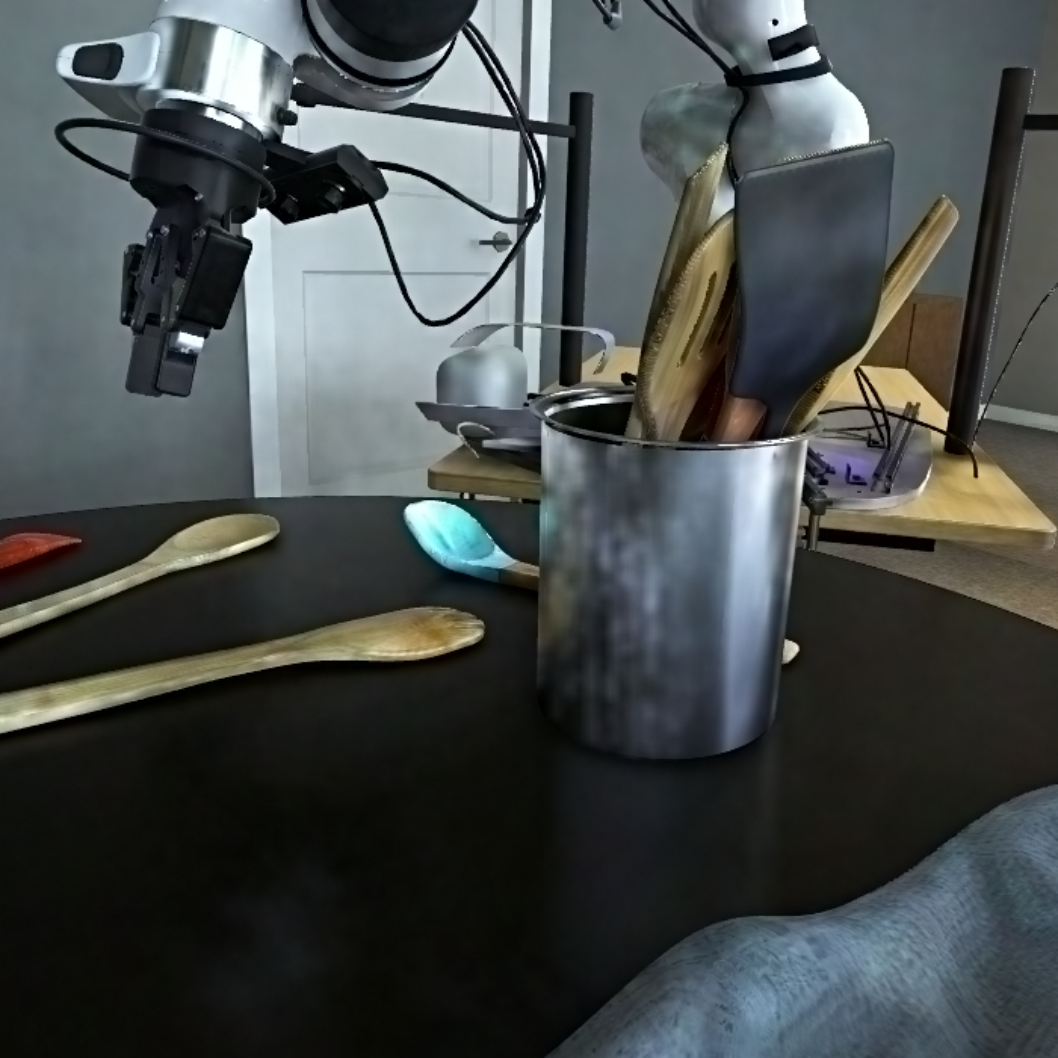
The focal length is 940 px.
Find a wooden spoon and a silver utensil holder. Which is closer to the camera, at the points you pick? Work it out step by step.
Wooden spoon: at (219, 541), depth ≈ 69.0 cm
Silver utensil holder: at (664, 676), depth ≈ 43.6 cm
Compare the depths: 43.6 < 69.0
Closer: silver utensil holder
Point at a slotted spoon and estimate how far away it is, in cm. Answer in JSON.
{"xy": [673, 354], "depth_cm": 36.1}
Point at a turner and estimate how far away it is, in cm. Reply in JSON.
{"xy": [801, 259], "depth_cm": 35.6}
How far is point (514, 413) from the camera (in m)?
1.059
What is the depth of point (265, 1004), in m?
0.301
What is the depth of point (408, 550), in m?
0.710
